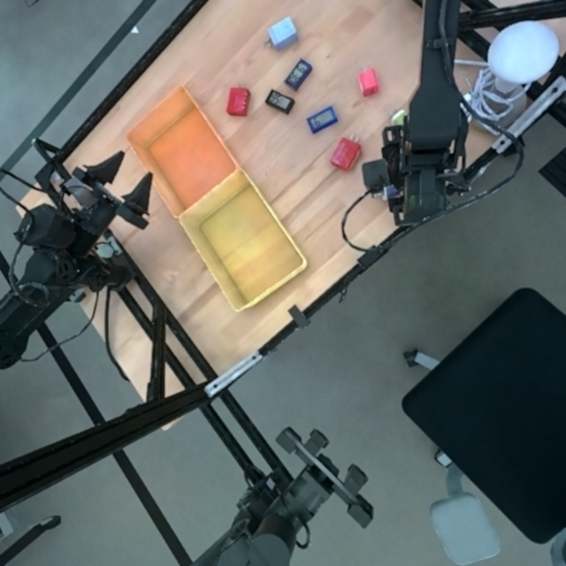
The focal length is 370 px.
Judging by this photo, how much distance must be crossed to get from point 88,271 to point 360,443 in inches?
50.35

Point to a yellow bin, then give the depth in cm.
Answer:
(253, 246), 83.7 cm

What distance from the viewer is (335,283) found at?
785mm

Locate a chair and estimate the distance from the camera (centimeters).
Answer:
(484,425), 99.2 centimeters

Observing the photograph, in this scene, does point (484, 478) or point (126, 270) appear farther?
point (484, 478)

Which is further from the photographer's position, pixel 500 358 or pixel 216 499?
pixel 216 499

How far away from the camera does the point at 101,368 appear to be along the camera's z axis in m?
1.921

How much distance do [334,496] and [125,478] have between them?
3.406ft

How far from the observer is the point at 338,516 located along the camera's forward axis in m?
1.565

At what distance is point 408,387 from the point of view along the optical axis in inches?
59.86

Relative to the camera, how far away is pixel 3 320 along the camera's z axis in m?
0.707

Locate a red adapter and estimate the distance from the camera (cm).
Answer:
(348, 158), 76.6 cm

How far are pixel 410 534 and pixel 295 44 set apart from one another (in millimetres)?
1737

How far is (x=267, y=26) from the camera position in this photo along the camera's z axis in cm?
86.1

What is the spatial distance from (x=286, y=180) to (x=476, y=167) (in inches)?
15.04

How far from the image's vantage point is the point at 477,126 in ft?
2.350

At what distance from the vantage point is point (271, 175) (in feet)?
2.749

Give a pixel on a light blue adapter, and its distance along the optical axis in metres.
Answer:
(279, 38), 0.821 metres

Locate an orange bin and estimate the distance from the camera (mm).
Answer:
(176, 140), 905 mm

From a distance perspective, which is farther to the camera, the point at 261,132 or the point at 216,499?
the point at 216,499

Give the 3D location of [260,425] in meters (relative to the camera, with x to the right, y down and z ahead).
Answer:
(-0.101, 0.642, 1.677)

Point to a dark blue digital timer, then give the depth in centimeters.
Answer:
(305, 71), 81.4 centimeters

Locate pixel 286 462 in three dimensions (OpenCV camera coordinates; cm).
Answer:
(1.4, 78.9, 163.7)
